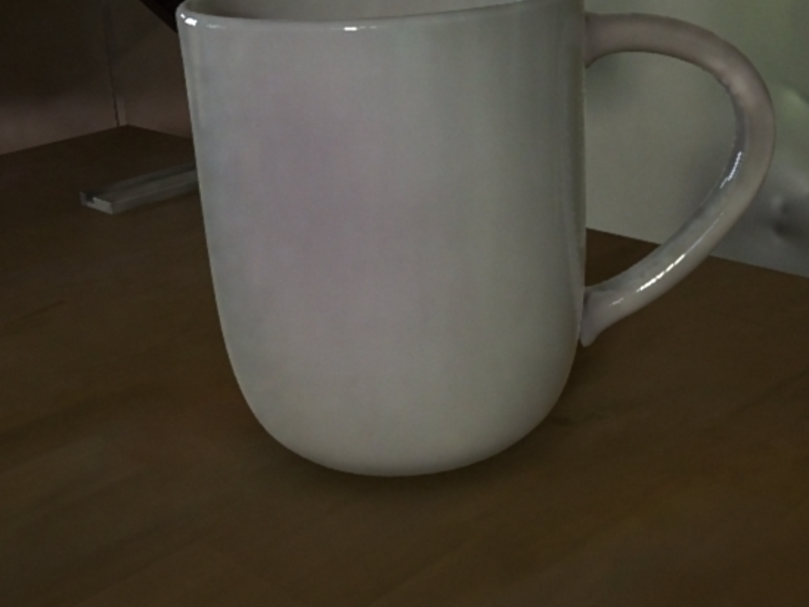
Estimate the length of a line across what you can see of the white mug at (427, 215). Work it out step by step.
Actual size ≈ 11.7 cm
Endpoints: (207, 245), (767, 170)
Size in pixels = √((767 - 207)² + (245 - 170)²) = 565 px
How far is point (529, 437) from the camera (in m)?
0.265
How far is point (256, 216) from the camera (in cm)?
23.0
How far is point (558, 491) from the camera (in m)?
0.243
